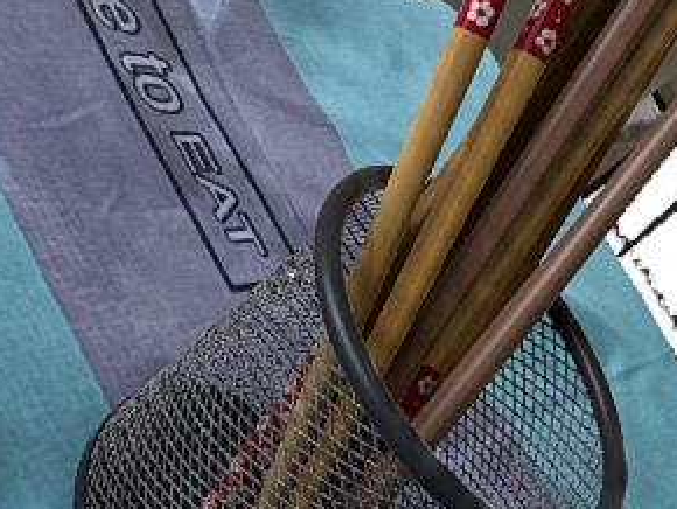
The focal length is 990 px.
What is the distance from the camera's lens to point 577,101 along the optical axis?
0.221 metres

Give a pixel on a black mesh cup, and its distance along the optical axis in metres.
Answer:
(187, 437), 0.266 metres

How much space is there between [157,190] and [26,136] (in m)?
0.044

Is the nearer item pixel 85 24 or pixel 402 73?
pixel 85 24

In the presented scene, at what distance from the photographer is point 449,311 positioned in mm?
223

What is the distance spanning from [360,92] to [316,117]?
0.055 meters

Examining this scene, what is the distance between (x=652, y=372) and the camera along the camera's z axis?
0.521 metres

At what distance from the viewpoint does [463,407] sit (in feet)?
0.740

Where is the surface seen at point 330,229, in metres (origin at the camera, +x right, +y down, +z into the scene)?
(-0.001, -0.004, 0.188)

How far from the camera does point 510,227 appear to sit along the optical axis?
22.3cm

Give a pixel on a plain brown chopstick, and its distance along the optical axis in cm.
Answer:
[531, 297], 22.6 cm

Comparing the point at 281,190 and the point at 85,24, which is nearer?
the point at 85,24

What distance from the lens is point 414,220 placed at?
0.725ft

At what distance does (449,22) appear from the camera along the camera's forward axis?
59.8 cm

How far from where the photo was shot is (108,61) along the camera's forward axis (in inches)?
13.50

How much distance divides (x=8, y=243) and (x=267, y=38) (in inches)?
7.65

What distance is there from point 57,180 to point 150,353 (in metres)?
0.059

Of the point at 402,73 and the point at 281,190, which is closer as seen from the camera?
the point at 281,190

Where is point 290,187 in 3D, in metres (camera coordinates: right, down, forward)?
(-0.018, -0.024, 0.378)
